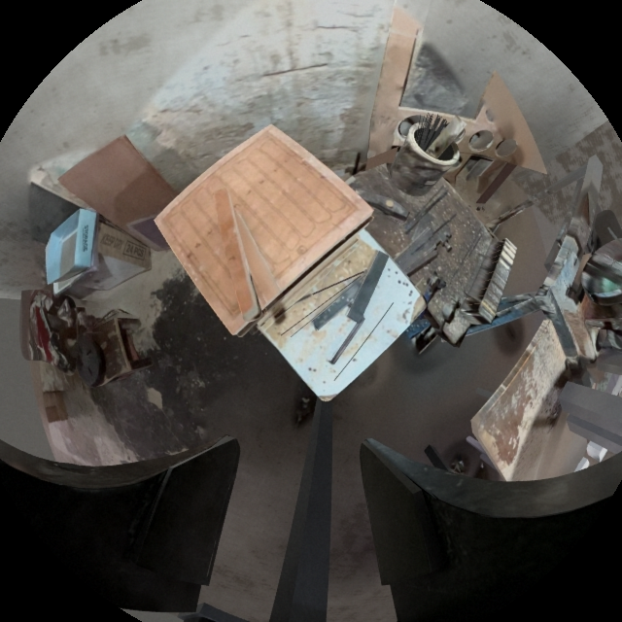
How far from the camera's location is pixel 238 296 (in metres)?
0.27

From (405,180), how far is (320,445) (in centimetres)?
59.0

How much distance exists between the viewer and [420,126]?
0.34 metres

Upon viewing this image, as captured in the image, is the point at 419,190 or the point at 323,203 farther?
the point at 419,190

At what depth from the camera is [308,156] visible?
0.972ft

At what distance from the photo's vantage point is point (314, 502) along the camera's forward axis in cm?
29.1

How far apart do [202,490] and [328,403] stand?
2.448 ft

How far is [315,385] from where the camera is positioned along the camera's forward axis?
0.42 m

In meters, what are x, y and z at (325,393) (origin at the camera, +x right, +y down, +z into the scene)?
(0.025, 0.146, 0.416)

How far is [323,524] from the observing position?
252mm

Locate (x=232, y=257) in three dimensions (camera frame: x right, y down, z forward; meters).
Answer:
(-0.093, -0.064, 0.275)

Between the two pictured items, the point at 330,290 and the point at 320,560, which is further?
the point at 330,290

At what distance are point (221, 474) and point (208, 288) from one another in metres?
0.25

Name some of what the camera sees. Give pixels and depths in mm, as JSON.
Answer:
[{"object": "wooden board", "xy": [289, 238], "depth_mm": 289}, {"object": "stool", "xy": [312, 348], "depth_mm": 421}]

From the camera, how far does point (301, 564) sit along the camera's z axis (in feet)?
0.56

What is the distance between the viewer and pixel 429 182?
15.75 inches

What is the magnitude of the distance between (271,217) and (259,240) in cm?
3.4

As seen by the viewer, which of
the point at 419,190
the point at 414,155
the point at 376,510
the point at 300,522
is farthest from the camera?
the point at 419,190
